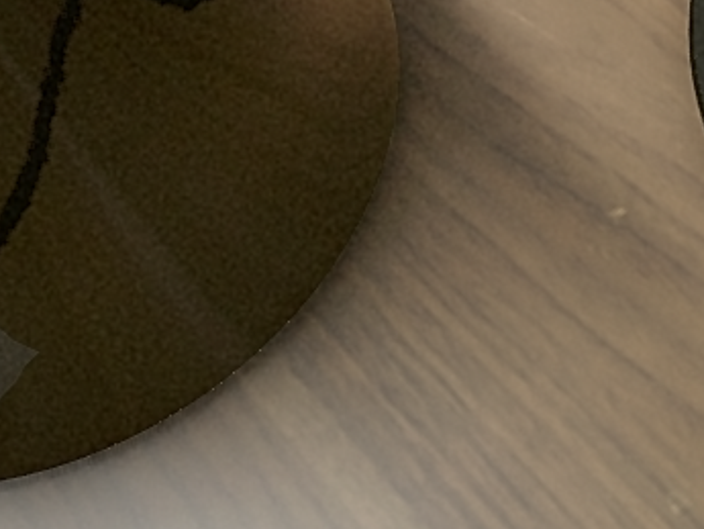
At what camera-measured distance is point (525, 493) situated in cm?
33.7

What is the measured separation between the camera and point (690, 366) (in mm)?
342

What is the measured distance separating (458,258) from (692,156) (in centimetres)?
5.3

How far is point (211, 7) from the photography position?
12.00 inches

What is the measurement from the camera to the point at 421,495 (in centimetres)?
34.1

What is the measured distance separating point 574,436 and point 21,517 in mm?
108

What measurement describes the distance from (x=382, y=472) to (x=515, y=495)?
26mm

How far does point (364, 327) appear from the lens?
361 mm

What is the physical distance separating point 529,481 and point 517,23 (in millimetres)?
106

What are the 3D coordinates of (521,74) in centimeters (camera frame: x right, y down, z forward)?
(3.6, -4.1, 38.2)

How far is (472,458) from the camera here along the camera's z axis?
34.3cm

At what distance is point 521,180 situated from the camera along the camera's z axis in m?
0.37

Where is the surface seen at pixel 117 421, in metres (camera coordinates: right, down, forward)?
(-0.045, 0.030, 0.353)

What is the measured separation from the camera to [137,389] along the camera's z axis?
0.35 meters

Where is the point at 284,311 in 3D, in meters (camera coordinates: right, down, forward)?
(-0.013, 0.009, 0.360)

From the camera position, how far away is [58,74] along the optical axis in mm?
285

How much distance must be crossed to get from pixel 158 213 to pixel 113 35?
43 mm

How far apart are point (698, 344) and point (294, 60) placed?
95 mm
